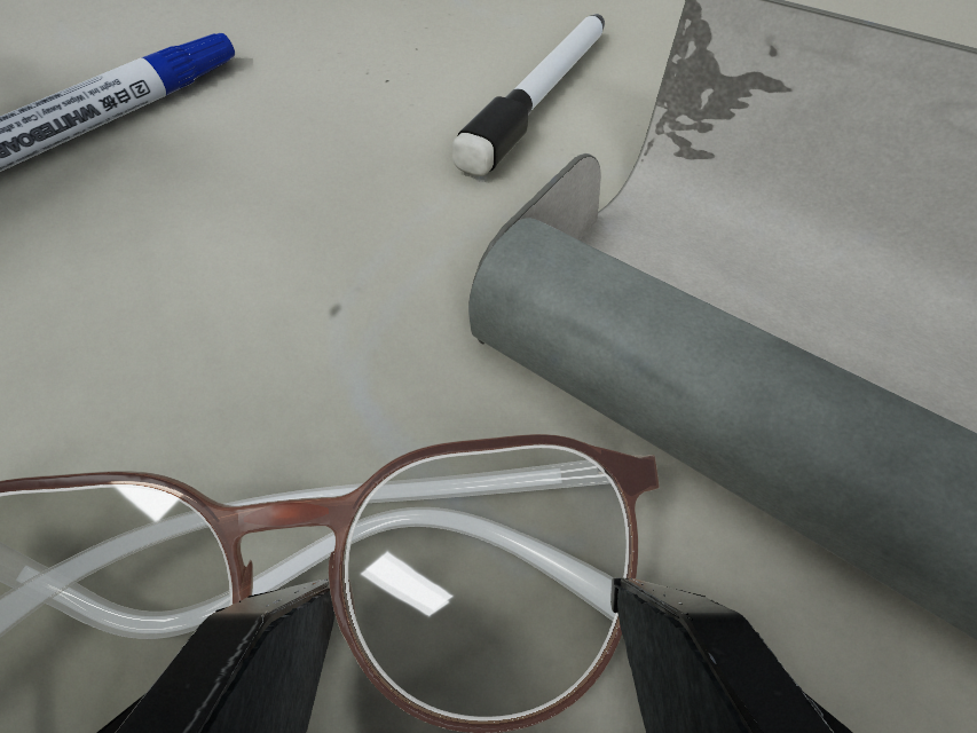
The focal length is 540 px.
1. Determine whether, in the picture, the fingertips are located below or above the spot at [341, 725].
above
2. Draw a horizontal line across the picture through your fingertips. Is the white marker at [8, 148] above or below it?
above
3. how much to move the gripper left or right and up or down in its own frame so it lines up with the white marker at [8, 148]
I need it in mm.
left 149 millimeters, up 95 millimeters
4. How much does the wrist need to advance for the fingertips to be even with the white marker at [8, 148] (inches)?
3.7 inches
